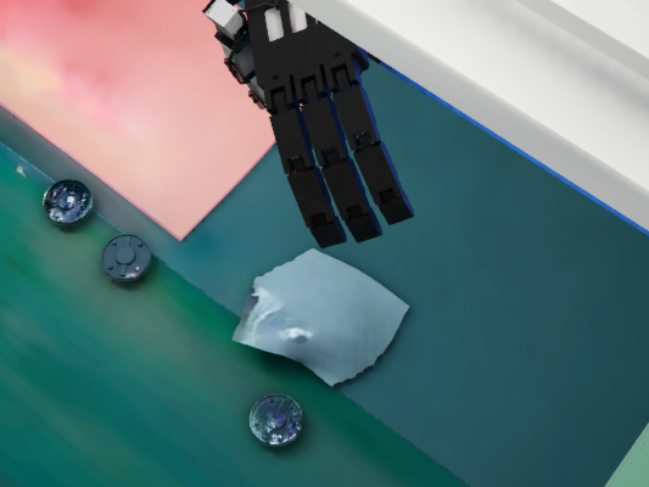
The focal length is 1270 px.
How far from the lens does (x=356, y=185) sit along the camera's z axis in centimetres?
123.2

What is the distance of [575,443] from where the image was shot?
1.663m

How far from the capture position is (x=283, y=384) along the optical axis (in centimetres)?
170.7

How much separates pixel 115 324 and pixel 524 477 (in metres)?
0.588

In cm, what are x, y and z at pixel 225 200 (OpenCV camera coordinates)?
(-14.1, -6.2, 181.9)

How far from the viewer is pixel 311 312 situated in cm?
170.2

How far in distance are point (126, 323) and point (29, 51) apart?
1.543 ft

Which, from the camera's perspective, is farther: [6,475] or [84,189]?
[84,189]

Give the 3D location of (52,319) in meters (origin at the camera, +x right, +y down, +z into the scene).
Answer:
(-0.375, 0.105, 1.753)

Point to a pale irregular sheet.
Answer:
[312, 314]

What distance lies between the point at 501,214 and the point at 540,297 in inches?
5.27

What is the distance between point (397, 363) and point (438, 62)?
1.004 meters

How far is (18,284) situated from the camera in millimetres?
1776

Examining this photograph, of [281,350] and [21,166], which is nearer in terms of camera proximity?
[281,350]

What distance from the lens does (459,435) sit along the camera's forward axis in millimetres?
1672

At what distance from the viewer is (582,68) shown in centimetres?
74.0

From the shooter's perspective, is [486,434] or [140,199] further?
[140,199]

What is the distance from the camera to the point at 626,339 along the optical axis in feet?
5.638
